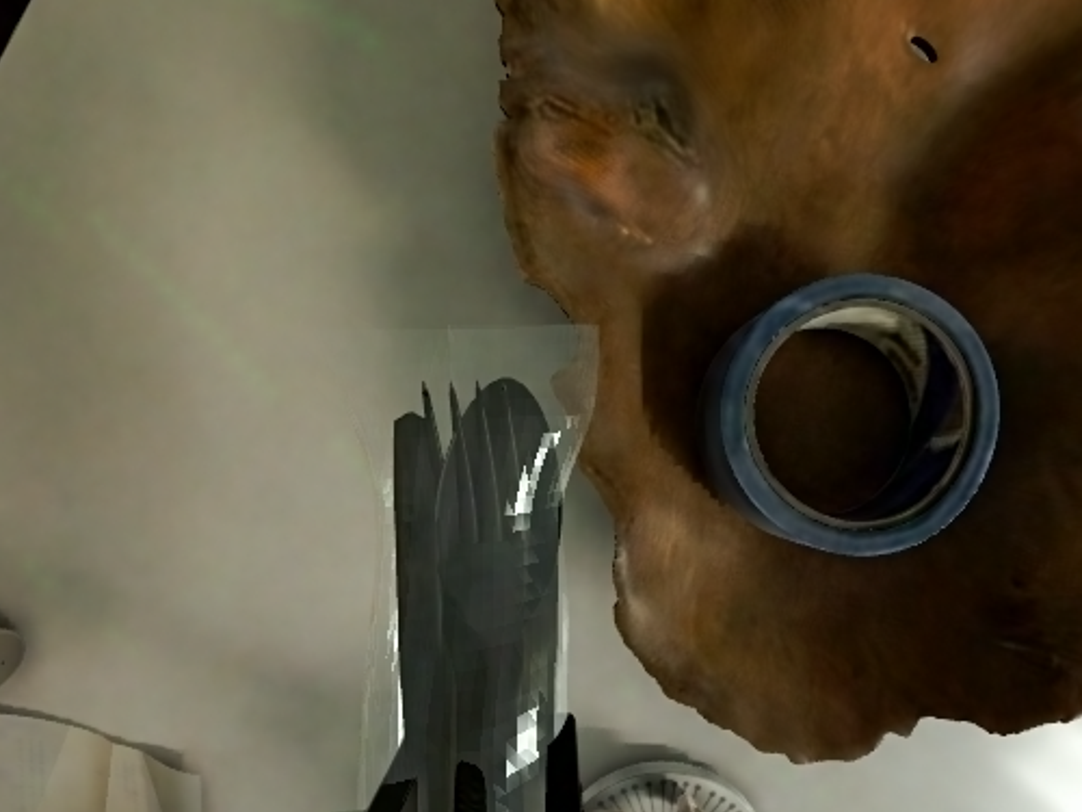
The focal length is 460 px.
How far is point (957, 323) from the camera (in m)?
0.157
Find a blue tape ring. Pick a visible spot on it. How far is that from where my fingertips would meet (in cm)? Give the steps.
Where the fingertips would meet: at (497, 747), depth: about 11.6 cm
Blue tape ring: at (955, 460), depth: about 15.8 cm
Forward = object depth - fingertip depth = 15.8 - 11.6 = 4.2 cm
Right of the fingertips: about 15.2 cm
Down from the fingertips: about -7.4 cm
Distance = sqrt(forward^2 + right^2 + down^2) = sqrt(4.2^2 + 15.2^2 + (-7.4)^2) = 17.4 cm
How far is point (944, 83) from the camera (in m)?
0.155
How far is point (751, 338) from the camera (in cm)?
15.5
